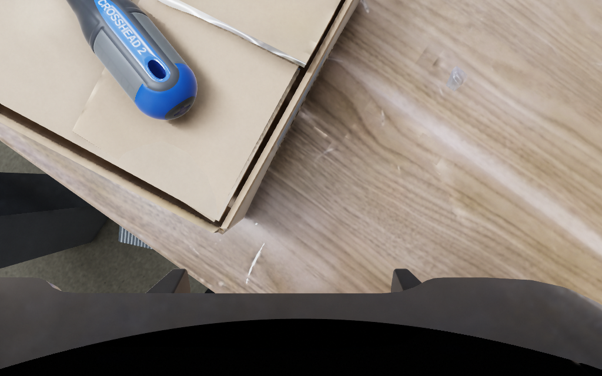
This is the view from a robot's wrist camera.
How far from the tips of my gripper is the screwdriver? About 147 millimetres
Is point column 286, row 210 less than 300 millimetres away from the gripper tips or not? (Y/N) Y
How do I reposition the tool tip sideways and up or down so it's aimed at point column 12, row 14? Left 158 millimetres and up 62 millimetres
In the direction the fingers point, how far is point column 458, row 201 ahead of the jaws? About 196 millimetres
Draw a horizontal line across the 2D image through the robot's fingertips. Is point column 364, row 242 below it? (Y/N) N
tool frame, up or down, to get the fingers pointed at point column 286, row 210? Down
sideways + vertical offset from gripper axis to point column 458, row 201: Right 135 millimetres and down 89 millimetres
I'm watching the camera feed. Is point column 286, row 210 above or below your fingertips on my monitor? Above
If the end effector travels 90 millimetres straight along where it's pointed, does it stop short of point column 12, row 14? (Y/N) Y
